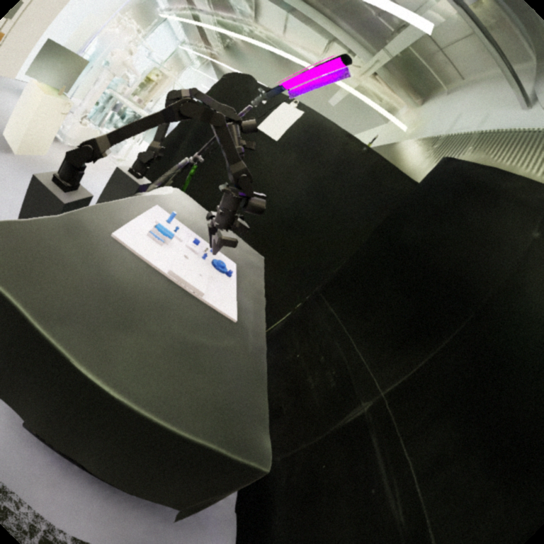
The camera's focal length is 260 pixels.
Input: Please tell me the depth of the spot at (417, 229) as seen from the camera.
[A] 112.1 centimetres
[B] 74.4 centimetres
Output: [A]
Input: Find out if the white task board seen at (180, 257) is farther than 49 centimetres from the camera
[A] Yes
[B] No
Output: [A]
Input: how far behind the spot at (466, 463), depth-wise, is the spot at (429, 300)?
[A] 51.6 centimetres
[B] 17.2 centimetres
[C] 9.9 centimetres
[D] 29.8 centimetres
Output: [A]
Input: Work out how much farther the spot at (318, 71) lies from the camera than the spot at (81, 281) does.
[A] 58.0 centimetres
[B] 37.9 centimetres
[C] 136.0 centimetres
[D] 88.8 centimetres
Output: [B]
